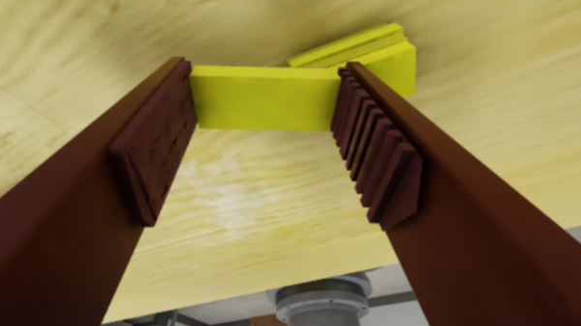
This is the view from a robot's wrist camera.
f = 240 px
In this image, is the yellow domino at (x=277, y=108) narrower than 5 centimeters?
Yes

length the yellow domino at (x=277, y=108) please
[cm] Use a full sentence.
The estimate for the length of the yellow domino at (x=277, y=108) is 4.5 centimeters.

